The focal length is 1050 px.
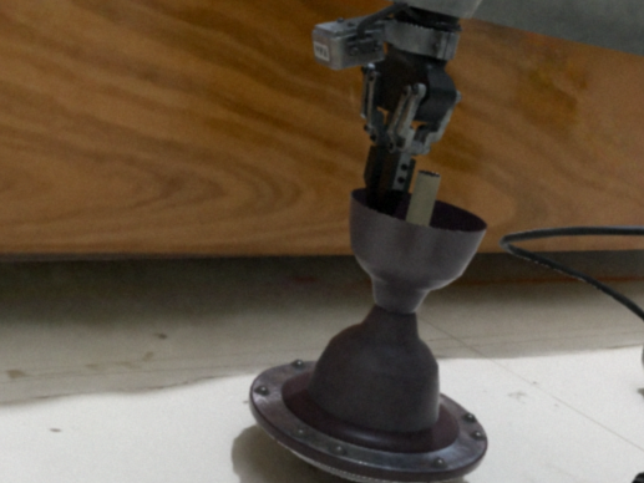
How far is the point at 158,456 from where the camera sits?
2.682 feet

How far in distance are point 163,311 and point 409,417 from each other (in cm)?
39.2

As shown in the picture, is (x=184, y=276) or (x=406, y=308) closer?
(x=406, y=308)

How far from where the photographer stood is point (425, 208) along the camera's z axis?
2.639 feet

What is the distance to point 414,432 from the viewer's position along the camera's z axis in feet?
2.665

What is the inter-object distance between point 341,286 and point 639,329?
1.432 feet

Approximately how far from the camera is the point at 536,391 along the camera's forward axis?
112.6 centimetres

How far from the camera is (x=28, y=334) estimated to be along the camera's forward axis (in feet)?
3.240

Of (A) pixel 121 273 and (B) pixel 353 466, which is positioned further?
(A) pixel 121 273

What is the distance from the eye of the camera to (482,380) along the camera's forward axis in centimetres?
112.4

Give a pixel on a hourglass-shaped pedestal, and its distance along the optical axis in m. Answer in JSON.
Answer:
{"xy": [393, 453], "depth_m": 0.787}

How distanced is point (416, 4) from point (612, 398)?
59.5cm

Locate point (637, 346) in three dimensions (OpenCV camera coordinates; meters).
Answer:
(0.414, 0.138, 1.365)

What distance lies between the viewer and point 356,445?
0.788 metres

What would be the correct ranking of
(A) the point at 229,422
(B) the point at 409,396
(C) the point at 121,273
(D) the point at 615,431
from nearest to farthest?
(B) the point at 409,396 < (A) the point at 229,422 < (D) the point at 615,431 < (C) the point at 121,273

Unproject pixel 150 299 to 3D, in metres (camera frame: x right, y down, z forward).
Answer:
(-0.185, 0.062, 1.145)

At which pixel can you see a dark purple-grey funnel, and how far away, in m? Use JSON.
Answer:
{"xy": [430, 260], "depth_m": 0.775}

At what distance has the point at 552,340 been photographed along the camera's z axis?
4.305ft

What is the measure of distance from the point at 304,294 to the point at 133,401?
0.407 metres
